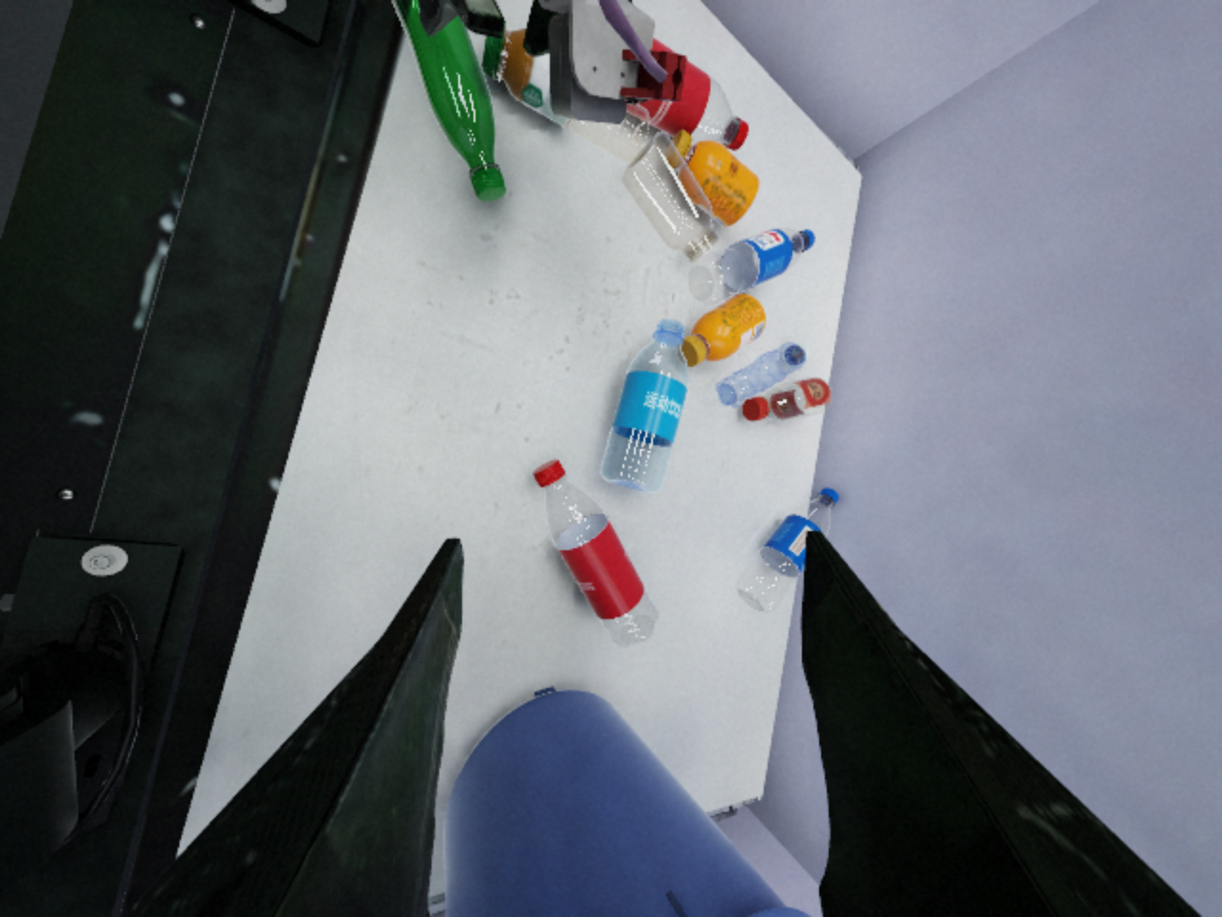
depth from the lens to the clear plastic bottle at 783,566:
21 inches
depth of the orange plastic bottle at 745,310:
19 inches
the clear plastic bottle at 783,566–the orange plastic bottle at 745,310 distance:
14 inches
